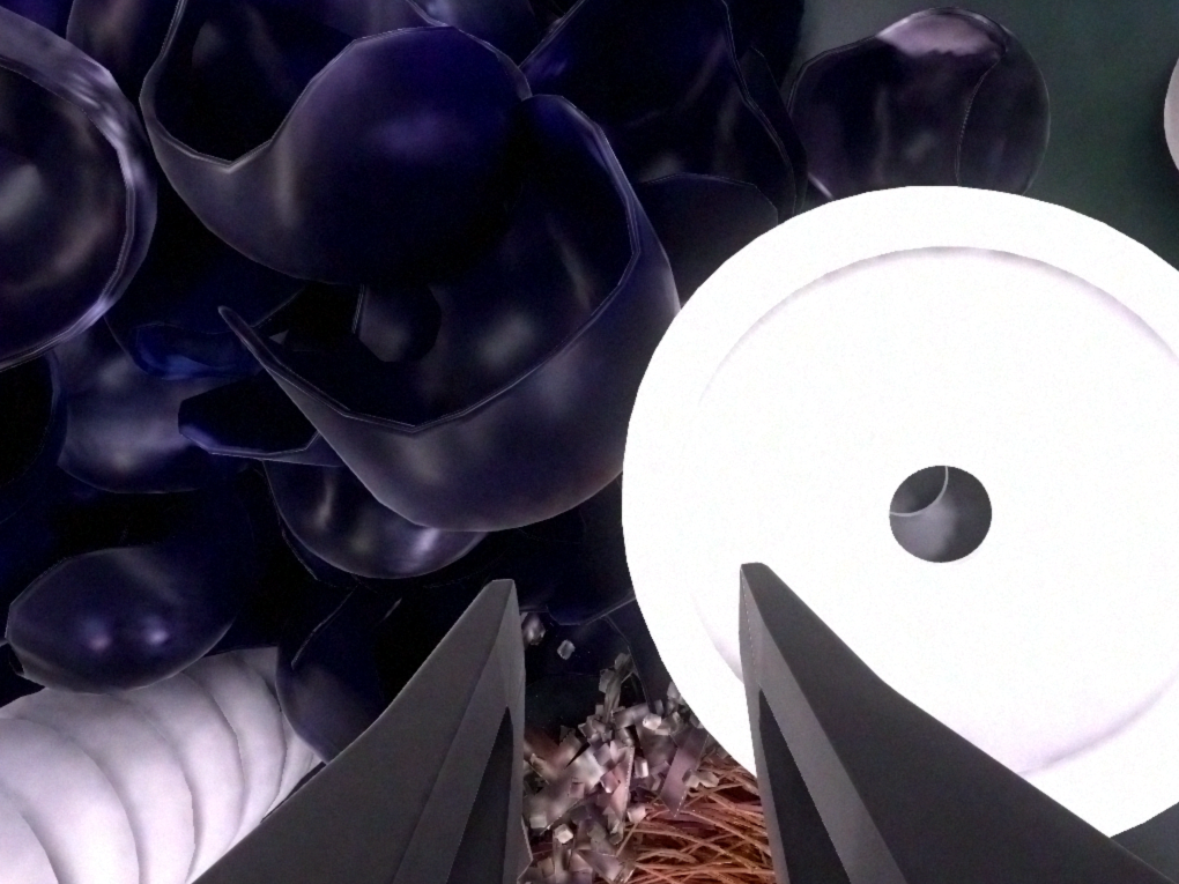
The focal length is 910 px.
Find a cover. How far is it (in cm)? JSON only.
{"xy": [506, 418], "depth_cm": 18.6}
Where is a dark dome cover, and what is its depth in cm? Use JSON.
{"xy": [412, 127], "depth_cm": 21.8}
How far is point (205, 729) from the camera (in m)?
0.39
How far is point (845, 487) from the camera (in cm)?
14.7
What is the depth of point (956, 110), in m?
0.43
